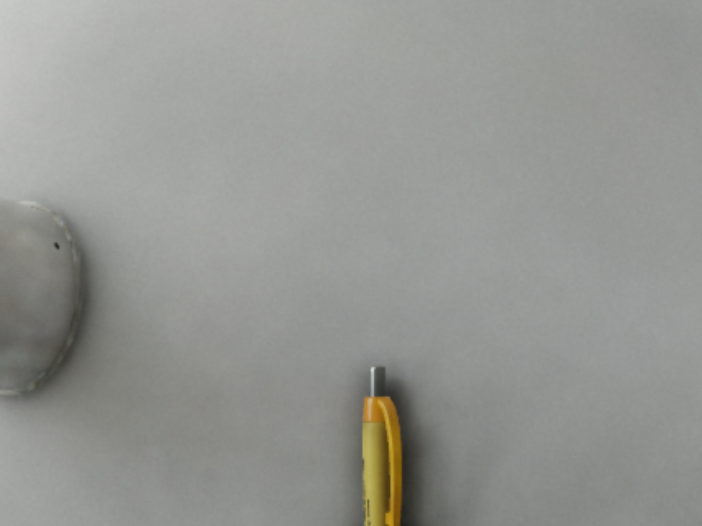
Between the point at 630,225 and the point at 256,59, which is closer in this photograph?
the point at 630,225

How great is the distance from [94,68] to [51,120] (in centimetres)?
3.3

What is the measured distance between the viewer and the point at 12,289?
15.0cm

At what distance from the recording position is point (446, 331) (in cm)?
18.0

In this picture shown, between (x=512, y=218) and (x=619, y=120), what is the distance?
76mm

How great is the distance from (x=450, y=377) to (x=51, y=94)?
0.230 m

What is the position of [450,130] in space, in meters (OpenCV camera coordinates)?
(0.040, -0.055, 0.201)

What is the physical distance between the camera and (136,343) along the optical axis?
0.184 meters

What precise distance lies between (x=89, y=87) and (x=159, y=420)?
0.161 metres

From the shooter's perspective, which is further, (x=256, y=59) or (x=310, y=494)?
(x=256, y=59)

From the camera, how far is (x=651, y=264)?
7.23 inches

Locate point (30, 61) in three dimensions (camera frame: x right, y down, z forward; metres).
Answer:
(-0.174, -0.114, 0.224)

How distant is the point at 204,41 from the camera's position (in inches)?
8.58

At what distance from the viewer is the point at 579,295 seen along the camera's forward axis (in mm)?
182

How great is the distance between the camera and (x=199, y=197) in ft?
0.648

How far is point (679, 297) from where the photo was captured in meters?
0.180

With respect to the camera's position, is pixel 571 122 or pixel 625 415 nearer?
pixel 625 415
